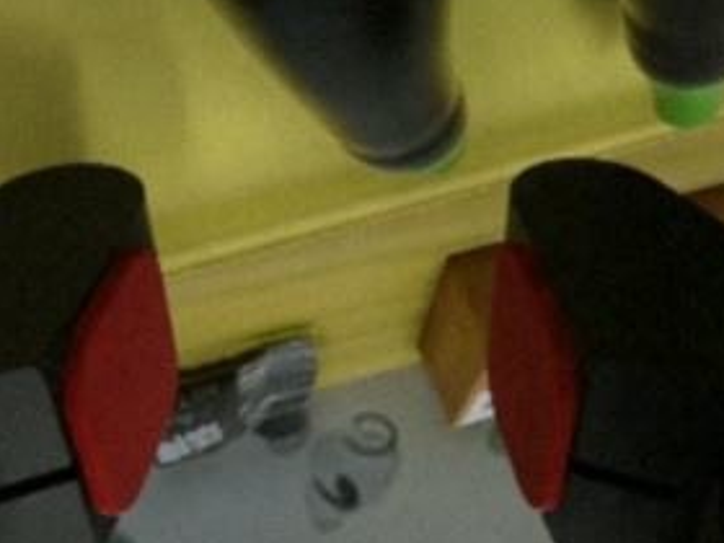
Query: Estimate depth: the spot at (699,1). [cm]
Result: Depth: 12.7 cm.
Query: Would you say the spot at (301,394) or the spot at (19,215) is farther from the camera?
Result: The farther one is the spot at (301,394).
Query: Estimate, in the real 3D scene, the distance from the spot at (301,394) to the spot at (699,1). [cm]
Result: I get 21.7 cm.
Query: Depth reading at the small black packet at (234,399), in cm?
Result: Depth: 26.9 cm.
